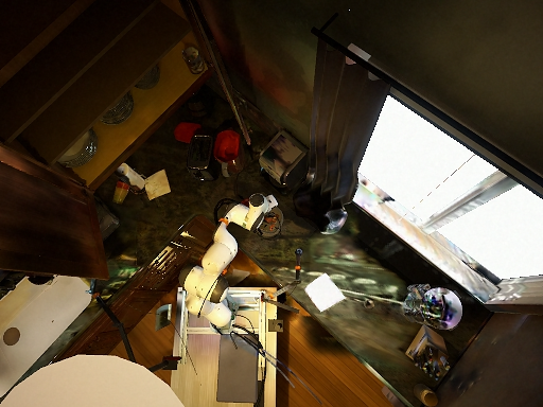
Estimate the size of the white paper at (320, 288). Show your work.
Real size ≈ 16.6 cm
Edges: (314, 279), (333, 304)
Size in pixels = √((333 − 314)² + (304 − 279)²) = 31 px
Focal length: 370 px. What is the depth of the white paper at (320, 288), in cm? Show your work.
Depth = focal length × real size / size in pixels = 370 × 16.6 / 31 = 198.1 cm
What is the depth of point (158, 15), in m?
1.672
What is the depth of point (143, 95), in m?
1.880
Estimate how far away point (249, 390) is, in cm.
202.1
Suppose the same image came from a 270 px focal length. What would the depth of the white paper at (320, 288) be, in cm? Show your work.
Depth = focal length × real size / size in pixels = 270 × 16.6 / 31 = 144.6 cm
